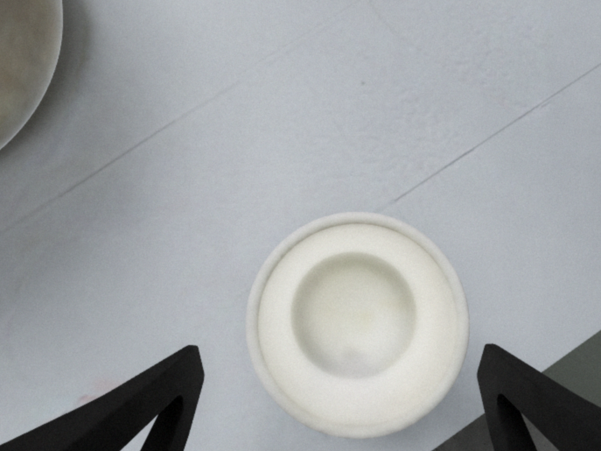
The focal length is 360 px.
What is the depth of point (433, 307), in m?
0.126
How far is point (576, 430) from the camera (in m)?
0.068
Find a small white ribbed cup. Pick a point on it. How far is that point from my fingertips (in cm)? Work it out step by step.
Where the fingertips would meet: at (340, 361), depth: about 11.3 cm
Small white ribbed cup: at (336, 292), depth: about 16.3 cm
Forward = object depth - fingertip depth = 16.3 - 11.3 = 5.0 cm
Right of the fingertips: about -0.3 cm
Down from the fingertips: about -1.8 cm
Straight-line distance = sqrt(forward^2 + right^2 + down^2) = sqrt(5.0^2 + (-0.3)^2 + (-1.8)^2) = 5.3 cm
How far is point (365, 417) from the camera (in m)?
0.105
